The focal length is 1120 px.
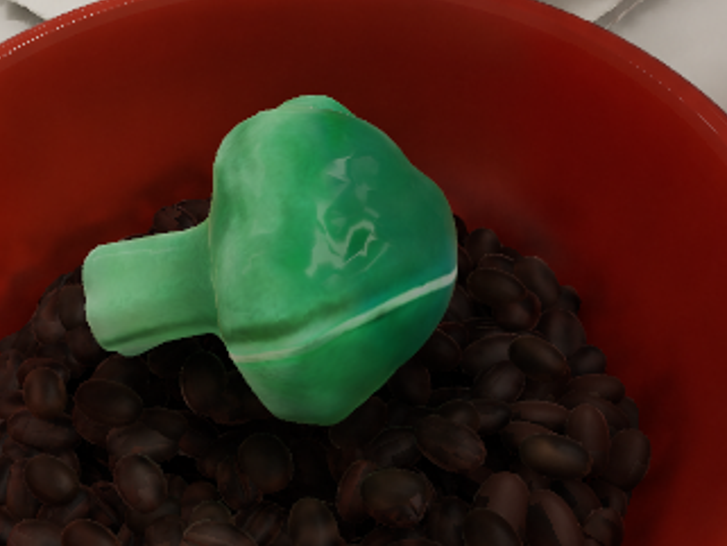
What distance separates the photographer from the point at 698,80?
0.291m

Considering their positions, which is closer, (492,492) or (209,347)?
(492,492)

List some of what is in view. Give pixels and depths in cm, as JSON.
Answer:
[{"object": "coffee bean", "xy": [483, 288], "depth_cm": 21.2}]

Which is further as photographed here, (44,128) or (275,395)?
(44,128)

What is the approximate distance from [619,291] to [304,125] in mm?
77

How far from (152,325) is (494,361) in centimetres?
6.2

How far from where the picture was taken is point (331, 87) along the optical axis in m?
0.237

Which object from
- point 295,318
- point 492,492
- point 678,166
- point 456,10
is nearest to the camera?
point 295,318

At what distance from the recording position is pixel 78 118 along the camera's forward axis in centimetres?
22.4

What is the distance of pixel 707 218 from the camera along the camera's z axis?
0.194m

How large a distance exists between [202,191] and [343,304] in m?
0.093

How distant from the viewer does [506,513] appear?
17.8 centimetres

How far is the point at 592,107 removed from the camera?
0.701ft

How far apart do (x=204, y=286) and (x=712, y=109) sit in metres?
0.091

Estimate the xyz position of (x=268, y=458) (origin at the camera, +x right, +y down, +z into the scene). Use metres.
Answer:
(-0.016, 0.031, 0.185)

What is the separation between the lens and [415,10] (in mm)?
225

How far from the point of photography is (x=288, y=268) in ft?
0.504

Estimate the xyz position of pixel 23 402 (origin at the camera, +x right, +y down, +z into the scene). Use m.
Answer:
(-0.063, 0.024, 0.201)
